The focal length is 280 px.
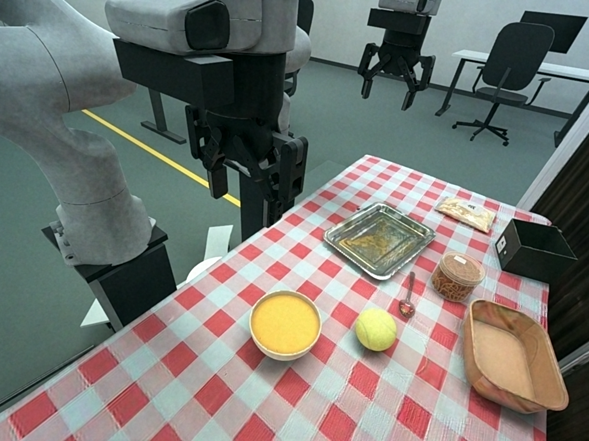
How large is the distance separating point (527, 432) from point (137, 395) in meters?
0.559

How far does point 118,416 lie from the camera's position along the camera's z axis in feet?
1.236

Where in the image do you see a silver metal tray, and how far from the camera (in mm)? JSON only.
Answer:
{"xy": [386, 250], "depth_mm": 677}

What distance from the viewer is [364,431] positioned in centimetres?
38.9

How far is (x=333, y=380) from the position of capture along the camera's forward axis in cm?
43.7

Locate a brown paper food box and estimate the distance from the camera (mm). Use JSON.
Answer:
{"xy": [526, 386], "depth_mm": 451}

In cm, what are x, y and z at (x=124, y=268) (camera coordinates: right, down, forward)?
(-34.7, 9.9, 57.5)

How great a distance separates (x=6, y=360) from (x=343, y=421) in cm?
130.4

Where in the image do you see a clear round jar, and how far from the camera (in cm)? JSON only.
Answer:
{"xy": [443, 288], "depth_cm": 57.1}

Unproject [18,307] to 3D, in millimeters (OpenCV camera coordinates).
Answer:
(-1164, 368, 1189)

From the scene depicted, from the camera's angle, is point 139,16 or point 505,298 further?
point 505,298

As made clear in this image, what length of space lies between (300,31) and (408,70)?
0.344 meters

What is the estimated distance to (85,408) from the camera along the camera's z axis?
1.250 ft

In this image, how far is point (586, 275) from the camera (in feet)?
2.593

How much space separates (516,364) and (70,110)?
0.823 metres

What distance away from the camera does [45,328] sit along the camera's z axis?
1130 mm

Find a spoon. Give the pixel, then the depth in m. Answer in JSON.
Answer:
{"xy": [410, 287], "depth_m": 0.584}

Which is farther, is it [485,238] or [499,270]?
[485,238]

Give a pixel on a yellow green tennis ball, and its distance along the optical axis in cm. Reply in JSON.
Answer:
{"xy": [371, 335], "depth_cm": 44.5}

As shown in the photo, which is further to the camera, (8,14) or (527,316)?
(527,316)

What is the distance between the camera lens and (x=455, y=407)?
42.2cm

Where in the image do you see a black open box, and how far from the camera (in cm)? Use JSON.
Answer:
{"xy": [550, 262], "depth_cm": 60.6}

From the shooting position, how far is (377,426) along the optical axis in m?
0.395
